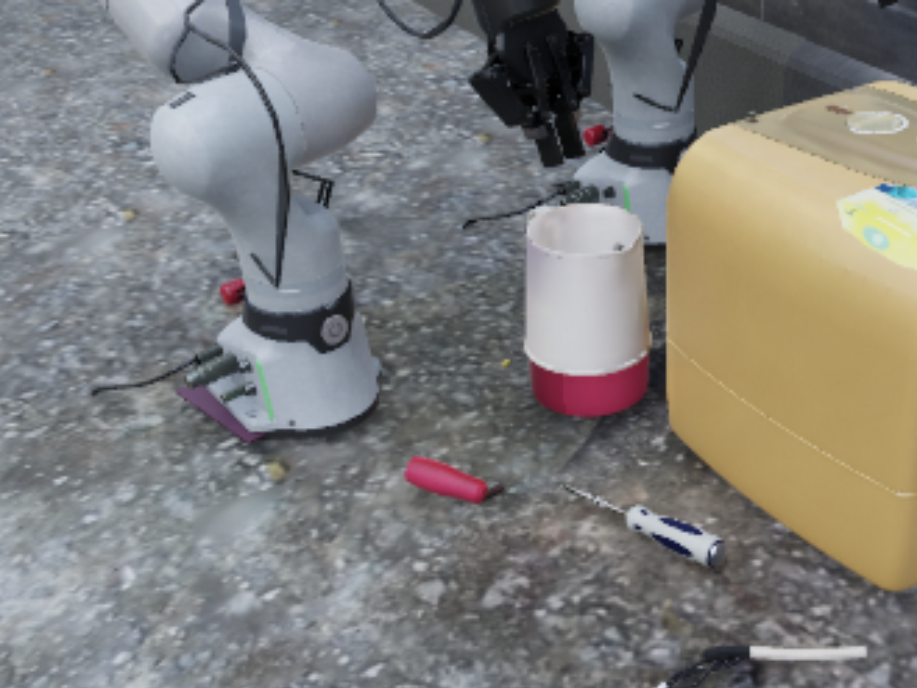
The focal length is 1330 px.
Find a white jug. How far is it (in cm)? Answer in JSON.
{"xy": [592, 279], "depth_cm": 144.1}
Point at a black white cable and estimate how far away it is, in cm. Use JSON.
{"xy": [762, 650], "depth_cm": 118.7}
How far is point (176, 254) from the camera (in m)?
1.935
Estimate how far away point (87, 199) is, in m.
2.116
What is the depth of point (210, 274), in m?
1.878
